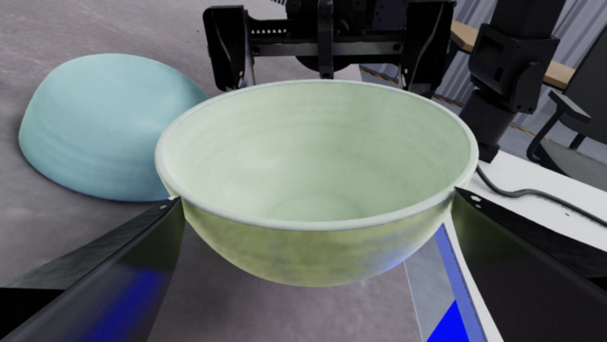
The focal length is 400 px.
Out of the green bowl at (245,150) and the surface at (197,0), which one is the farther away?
surface at (197,0)
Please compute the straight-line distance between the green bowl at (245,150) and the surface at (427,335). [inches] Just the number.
49.7
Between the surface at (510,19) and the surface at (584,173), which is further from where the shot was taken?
surface at (584,173)
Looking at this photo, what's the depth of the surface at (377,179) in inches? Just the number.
8.8
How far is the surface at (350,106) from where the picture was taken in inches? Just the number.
9.1
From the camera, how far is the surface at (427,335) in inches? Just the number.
50.6
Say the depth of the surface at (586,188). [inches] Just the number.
23.5
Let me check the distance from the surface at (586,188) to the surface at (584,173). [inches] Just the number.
49.9
